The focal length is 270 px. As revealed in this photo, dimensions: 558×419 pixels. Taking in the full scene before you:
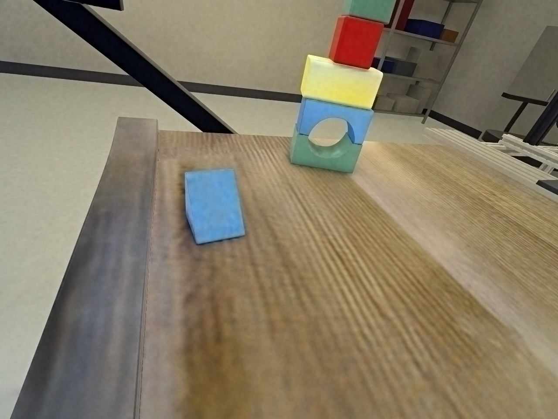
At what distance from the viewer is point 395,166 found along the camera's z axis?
30.3cm

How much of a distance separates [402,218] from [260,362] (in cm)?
15.8

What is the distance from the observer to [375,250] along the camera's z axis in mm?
177

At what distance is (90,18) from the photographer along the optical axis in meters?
0.212

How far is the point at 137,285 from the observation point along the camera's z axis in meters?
0.117

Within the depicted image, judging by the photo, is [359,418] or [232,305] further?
[232,305]

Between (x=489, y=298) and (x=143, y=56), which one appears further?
(x=143, y=56)

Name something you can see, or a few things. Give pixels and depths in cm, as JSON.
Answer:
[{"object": "blue triangle block", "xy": [216, 193], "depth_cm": 16.1}, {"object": "yellow rectangular block", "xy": [344, 81], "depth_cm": 21.9}, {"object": "green arch block", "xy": [343, 160], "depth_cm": 25.9}, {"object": "red cube block", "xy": [364, 35], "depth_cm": 19.9}, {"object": "blue arch block", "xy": [356, 129], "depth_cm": 24.1}]

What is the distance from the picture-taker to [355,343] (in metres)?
0.121

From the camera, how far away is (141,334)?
104mm

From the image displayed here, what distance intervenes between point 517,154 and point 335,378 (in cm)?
72.5

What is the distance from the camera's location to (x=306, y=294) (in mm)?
139

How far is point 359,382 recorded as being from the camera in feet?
0.354

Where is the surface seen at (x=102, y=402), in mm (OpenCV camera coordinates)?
(-53, 58, 83)

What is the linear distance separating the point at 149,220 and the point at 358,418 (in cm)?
13.2

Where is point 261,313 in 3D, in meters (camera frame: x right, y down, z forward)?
(-0.008, 0.047, 0.126)

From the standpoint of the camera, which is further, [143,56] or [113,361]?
[143,56]

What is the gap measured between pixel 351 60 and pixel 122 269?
0.206 meters
